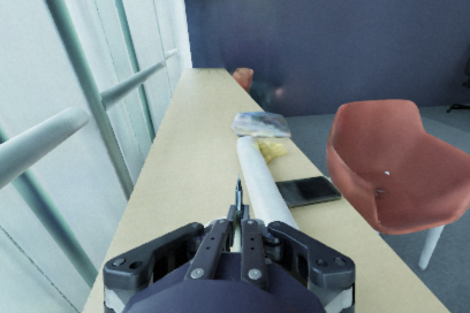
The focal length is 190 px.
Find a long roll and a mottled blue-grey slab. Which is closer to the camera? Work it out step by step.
Long roll: pixel (254, 163), depth ≈ 42.8 cm
Mottled blue-grey slab: pixel (266, 120), depth ≈ 75.9 cm
Compare the depths: 42.8 < 75.9
Closer: long roll
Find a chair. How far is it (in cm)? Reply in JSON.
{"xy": [391, 137], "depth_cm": 103.3}
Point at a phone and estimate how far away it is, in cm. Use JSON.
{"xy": [309, 188], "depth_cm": 42.8}
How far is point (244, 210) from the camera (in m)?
0.169
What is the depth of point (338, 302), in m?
0.088
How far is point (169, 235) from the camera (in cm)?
12.2
